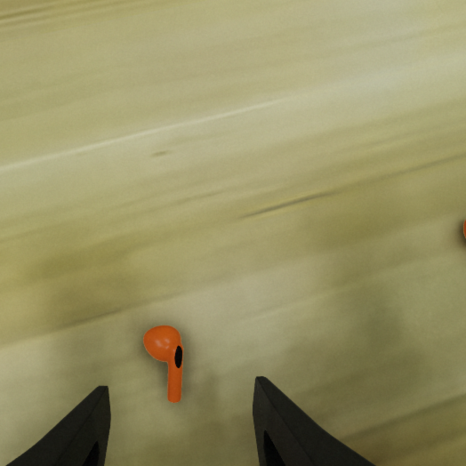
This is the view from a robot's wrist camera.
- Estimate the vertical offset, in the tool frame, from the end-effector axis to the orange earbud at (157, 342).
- down by 1.1 cm
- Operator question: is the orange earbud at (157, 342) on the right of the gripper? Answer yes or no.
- no
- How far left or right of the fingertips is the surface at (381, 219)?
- right by 10.5 cm
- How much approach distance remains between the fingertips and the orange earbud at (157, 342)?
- 4.3 cm
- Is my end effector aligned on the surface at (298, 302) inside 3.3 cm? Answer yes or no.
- no
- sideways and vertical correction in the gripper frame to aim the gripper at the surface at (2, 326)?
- left by 8.4 cm / down by 1.1 cm
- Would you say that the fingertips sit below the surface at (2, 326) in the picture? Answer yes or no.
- yes
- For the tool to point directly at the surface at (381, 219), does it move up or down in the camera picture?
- up
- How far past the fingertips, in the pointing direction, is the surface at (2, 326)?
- 5.7 cm
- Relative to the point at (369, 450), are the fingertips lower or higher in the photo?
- higher
